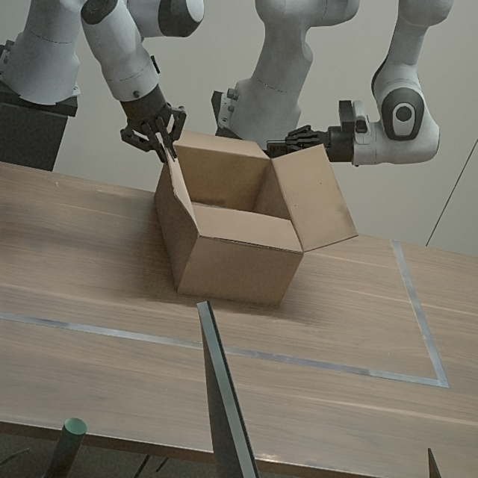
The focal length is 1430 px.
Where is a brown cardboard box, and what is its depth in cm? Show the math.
Pixel: (302, 216)
Edge pixels: (156, 209), (356, 230)
Size in pixels = sqrt((356 - 156)**2 + (230 - 209)**2) = 201 px
Actual size ~ 40.2 cm
Distance = focal length * actual size / size in pixels = 1430 * 40.2 / 201 = 286.0 cm
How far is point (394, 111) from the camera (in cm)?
286.0
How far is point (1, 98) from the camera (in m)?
2.963
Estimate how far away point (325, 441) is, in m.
2.399
